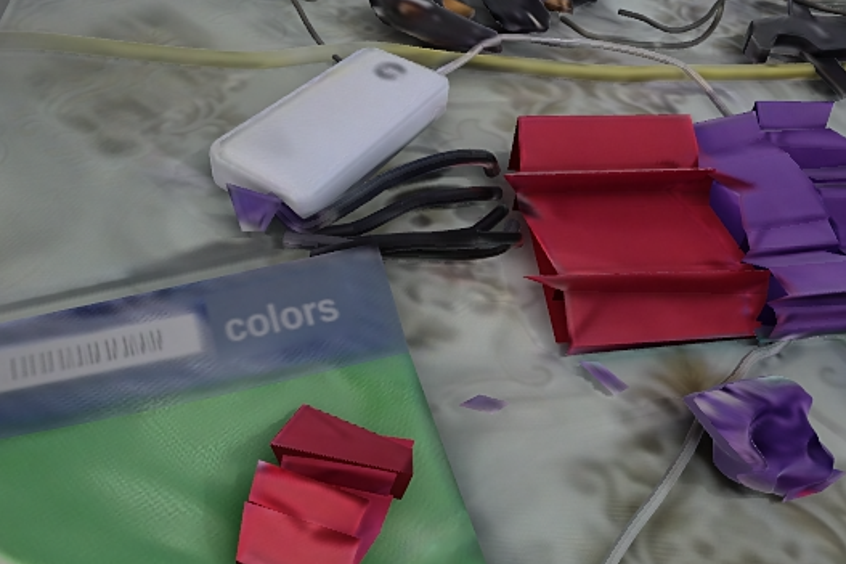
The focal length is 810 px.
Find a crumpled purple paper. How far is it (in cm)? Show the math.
Pixel: (774, 428)
Opposite edges: (738, 379), (793, 499)
Apparent span = √((793 - 738)² + (499 - 379)²) = 132 px
Actual span ≈ 5.7 cm
Distance = focal length × actual span / apparent span = 810 × 5.7 / 132 = 35.0 cm
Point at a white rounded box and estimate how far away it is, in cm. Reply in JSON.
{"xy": [398, 94], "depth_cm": 51.7}
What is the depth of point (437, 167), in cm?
48.9
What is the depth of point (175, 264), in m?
0.440
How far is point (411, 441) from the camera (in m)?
0.350
